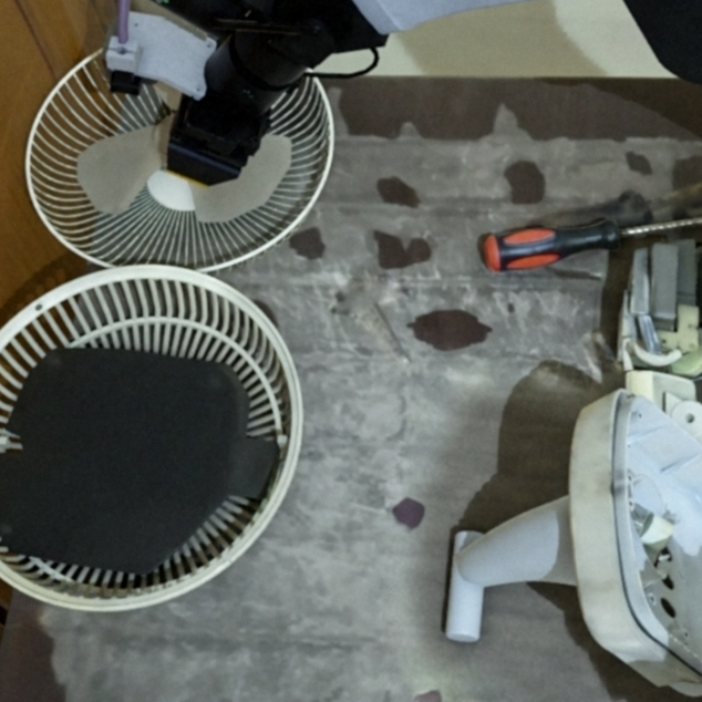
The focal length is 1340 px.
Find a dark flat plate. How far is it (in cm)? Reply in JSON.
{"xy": [141, 427], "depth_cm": 95.5}
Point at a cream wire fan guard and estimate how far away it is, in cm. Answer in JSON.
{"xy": [175, 189], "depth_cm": 108.0}
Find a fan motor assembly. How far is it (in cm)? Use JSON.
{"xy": [688, 280], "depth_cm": 95.3}
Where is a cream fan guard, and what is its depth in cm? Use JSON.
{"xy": [172, 589], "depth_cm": 85.8}
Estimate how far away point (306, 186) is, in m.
1.081
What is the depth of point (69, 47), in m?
1.233
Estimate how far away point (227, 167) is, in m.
1.017
